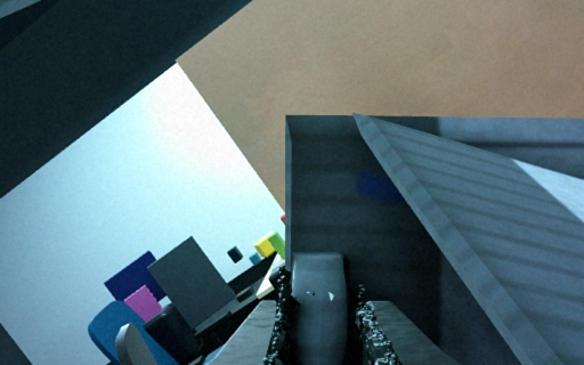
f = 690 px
Input: For this image, determine the depth of the point at (272, 148). In cm, please.
Output: Depth: 102.1 centimeters.
Input: Check whether the distance from the camera to the point at (527, 132) is below 10 centimeters.
Output: No
Input: Please estimate how far the point at (354, 105) lies from the point at (272, 148). In cm, please.
Output: About 13.6 centimeters, straight-line.
Input: distance camera the point at (541, 39)
In cm, please.
Output: It's roughly 94.8 centimeters from the lens.
Input: Please report the distance between the lens and the point at (297, 105). In cm, please.
Output: About 100.5 centimeters.
Input: Does the point at (310, 302) or the point at (354, 105) sit farther from the camera?
Output: That's the point at (354, 105).
Input: does the point at (270, 92) sit further than 49 centimeters away from the lens
Output: Yes
Input: How much is the distance from the point at (297, 105) to the point at (527, 132)? In cm, please.
Output: 86.4 centimeters or so.
